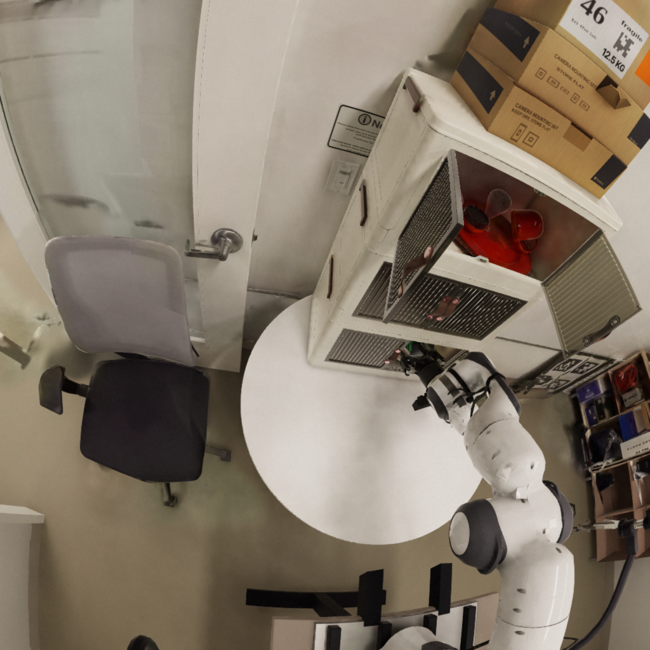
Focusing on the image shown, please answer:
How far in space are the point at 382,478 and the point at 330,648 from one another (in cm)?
52.9

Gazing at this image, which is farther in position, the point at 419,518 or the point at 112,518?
the point at 112,518

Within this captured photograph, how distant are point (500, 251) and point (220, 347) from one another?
3.959 feet

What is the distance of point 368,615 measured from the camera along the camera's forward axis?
1.804 ft

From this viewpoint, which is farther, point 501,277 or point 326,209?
point 326,209

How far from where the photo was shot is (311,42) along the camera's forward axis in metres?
0.54

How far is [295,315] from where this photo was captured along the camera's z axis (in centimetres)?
113.9

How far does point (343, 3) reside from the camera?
459 mm

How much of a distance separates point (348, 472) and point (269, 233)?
789 mm

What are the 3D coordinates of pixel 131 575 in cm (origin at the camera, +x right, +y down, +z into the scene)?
(-89.4, 115.9, 105.7)

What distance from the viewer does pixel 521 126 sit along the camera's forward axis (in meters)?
0.39

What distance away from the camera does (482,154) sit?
411 millimetres

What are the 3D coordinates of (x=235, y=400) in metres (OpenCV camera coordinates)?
(-0.459, 0.387, 1.650)

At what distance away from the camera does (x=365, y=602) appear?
567mm

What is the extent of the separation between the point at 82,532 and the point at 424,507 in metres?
1.53

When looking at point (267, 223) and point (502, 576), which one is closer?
point (502, 576)

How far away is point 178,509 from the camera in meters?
1.30
